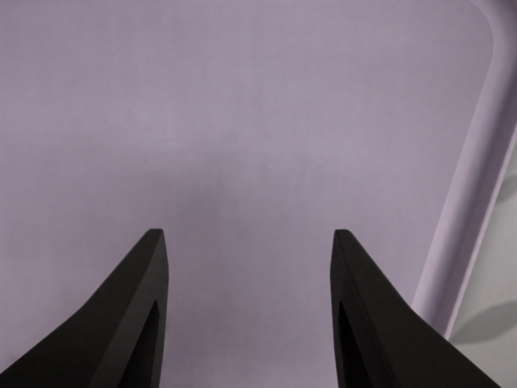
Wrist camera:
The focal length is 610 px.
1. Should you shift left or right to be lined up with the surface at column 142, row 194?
left
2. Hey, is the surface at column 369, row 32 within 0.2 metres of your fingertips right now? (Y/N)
Y
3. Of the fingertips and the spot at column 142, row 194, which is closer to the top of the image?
the spot at column 142, row 194
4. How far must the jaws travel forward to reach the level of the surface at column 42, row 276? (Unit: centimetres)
about 5.8 centimetres
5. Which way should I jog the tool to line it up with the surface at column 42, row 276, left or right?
left
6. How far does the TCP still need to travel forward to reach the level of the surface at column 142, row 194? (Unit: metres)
about 0.073 metres
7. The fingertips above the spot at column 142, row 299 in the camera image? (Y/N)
Y
